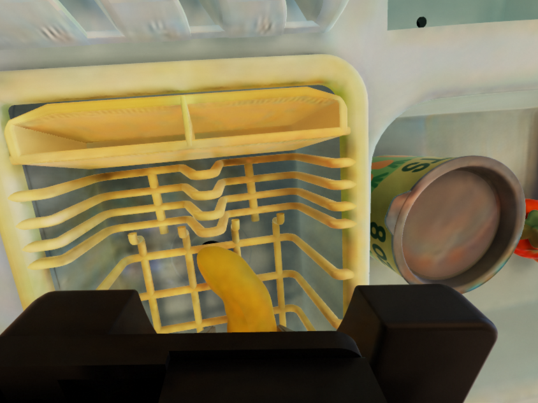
Q: What three-part shift, in the hand's frame, reaches the point at (482, 41)?
A: Shift 9.0 cm to the right, 14.7 cm up and 0.8 cm forward.
Q: In the direction the gripper is pointing, how far off is the point at (304, 224)?
A: Looks like 2.6 cm.
Q: Is it a move to the right to line the TCP up with the point at (102, 241)? Write 1 for yes and 0 for no.
A: 0
Q: Relative to the claw's center line in the wrist camera, how far up or down is the point at (304, 224)?
A: That's 5.7 cm up, gripper frame.
Q: Is it a move to the right to line the TCP up with the point at (304, 224)? Write 1 for yes and 0 for no.
A: 1
